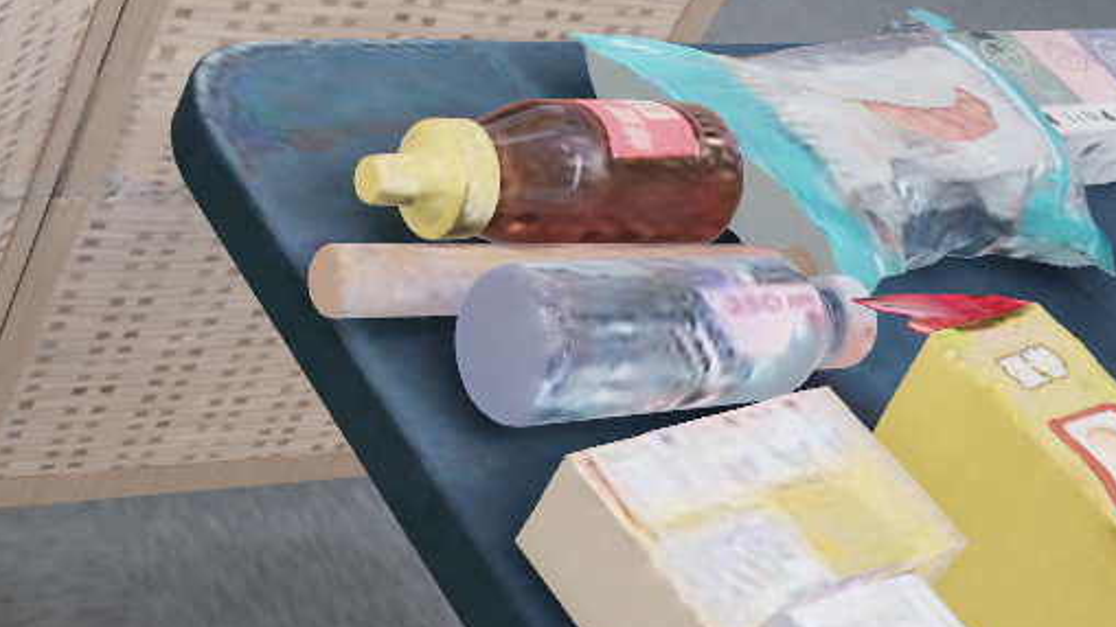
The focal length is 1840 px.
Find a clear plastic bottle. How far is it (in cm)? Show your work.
Position in the image: (755, 327)
Edge pixels: (644, 258), (657, 411)
Apparent span = √((657 - 644)² + (411 - 258)²) = 154 px
Real span ≈ 5.1 cm
Depth = focal length · real span / apparent span = 1840 · 5.1 / 154 = 60.9 cm
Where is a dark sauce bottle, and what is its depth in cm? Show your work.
Position in the image: (577, 183)
Edge pixels: (609, 101), (609, 242)
Apparent span = 242 - 101 = 141 px
Real span ≈ 5.2 cm
Depth = focal length · real span / apparent span = 1840 · 5.2 / 141 = 67.9 cm
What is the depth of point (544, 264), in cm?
59.6
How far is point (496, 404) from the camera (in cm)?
59.0
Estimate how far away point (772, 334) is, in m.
0.63
